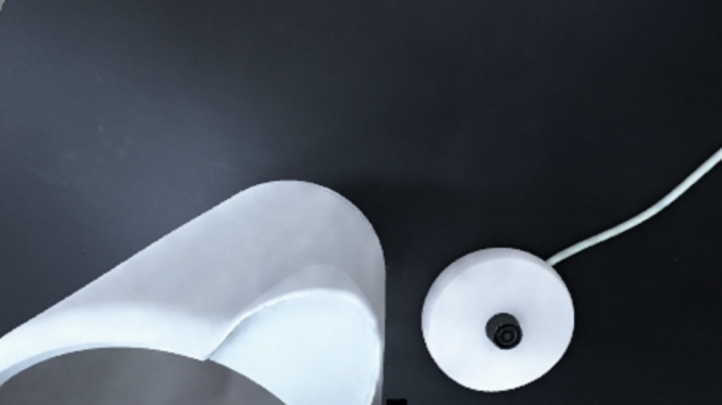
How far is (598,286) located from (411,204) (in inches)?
7.42

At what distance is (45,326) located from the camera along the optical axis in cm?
8.1

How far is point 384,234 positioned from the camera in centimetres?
28.3

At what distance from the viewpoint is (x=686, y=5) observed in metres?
0.237

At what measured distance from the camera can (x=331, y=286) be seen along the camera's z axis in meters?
0.082

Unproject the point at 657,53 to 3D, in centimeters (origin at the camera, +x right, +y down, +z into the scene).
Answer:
(23.6, -11.8, 24.5)

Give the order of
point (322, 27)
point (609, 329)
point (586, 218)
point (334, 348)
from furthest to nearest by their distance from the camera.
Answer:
1. point (609, 329)
2. point (586, 218)
3. point (322, 27)
4. point (334, 348)

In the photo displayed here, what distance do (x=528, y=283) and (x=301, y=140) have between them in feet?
0.741

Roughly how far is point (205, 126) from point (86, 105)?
0.095 m

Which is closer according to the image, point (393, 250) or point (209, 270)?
point (209, 270)

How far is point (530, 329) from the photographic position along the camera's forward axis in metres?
0.280

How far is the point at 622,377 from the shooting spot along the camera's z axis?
30.5 centimetres

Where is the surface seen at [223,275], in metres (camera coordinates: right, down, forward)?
(-0.040, 0.022, 0.098)

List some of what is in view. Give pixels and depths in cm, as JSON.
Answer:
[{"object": "white kettle power cord", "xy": [657, 207], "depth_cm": 26.4}]

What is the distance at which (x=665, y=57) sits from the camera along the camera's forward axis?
0.804ft

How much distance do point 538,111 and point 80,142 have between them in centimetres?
37.6

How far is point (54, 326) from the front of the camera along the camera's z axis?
80 millimetres

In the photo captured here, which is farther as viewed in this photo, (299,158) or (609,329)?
(609,329)
